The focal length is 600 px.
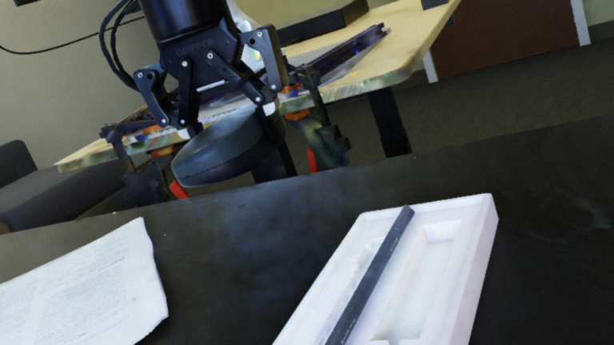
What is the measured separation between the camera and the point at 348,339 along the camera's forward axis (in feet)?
0.934

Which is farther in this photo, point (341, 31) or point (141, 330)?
point (341, 31)

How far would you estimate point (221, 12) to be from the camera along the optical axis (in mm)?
525

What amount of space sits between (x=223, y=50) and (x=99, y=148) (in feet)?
2.135

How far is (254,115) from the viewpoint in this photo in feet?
1.810

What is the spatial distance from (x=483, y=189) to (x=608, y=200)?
0.091m

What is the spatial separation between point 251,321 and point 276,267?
65 mm

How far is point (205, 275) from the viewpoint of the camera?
1.498 feet

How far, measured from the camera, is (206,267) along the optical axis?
0.471 metres

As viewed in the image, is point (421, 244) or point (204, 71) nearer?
point (421, 244)

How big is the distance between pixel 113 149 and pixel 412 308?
2.743 feet

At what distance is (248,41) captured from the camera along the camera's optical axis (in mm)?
527

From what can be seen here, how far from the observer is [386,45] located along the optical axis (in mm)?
1081

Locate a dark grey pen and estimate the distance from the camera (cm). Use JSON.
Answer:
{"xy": [336, 336], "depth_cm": 27.6}

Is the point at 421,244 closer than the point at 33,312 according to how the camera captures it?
Yes

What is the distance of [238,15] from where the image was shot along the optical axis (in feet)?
3.339

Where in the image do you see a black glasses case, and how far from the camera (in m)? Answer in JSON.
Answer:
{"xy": [226, 149], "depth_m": 0.502}

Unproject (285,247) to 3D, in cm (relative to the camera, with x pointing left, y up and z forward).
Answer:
(1.6, -5.7, 45.4)

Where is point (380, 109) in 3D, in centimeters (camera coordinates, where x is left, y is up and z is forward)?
(-24.0, 20.4, 194.3)
